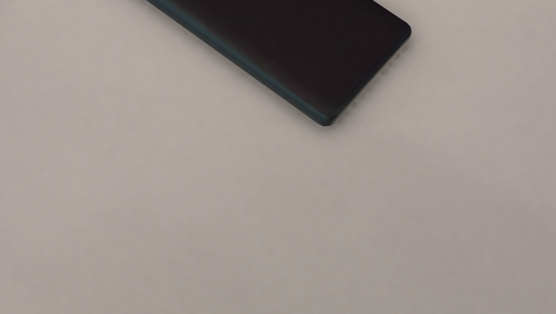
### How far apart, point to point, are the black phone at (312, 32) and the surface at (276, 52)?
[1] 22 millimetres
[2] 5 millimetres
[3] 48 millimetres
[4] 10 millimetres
[1]

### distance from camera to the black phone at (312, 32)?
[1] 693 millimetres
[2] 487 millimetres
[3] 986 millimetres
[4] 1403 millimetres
[2]

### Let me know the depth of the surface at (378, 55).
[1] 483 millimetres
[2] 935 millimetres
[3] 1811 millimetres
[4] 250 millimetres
[1]

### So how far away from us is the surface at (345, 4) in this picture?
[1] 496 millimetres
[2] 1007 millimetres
[1]

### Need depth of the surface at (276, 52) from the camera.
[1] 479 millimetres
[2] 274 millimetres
[1]

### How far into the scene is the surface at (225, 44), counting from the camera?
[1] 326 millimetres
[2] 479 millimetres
[2]

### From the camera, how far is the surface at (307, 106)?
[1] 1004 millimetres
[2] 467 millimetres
[2]

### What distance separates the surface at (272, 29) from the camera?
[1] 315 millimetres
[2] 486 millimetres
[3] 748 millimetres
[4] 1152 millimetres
[2]

